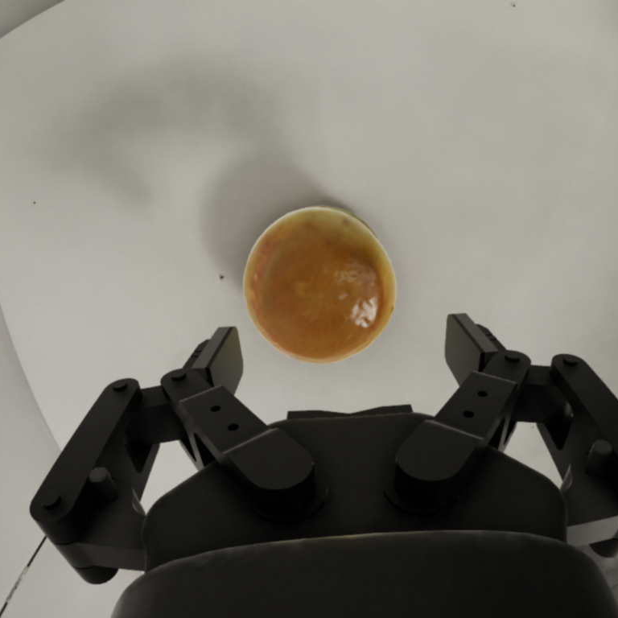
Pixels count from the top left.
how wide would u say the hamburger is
To grasp the hamburger, the gripper must open about 7.7 cm.
